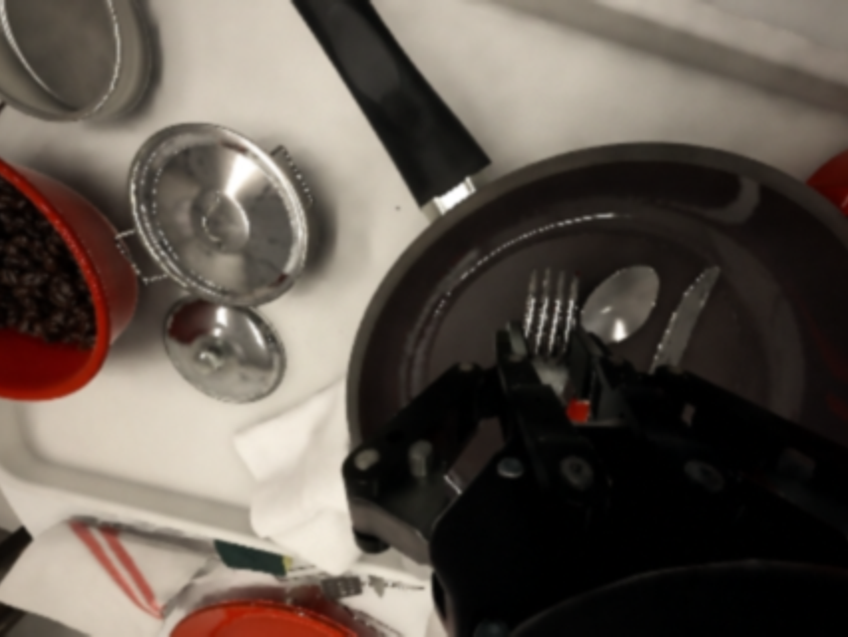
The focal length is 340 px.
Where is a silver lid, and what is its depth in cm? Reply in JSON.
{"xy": [208, 341], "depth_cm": 24.6}
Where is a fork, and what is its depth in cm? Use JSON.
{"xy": [560, 375], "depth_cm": 15.9}
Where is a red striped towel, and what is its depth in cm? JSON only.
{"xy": [128, 586], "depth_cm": 31.5}
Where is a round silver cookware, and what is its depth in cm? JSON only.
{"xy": [249, 215], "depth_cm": 18.7}
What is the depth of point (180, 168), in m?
0.183
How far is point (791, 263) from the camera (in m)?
0.190
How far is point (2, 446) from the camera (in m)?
0.289
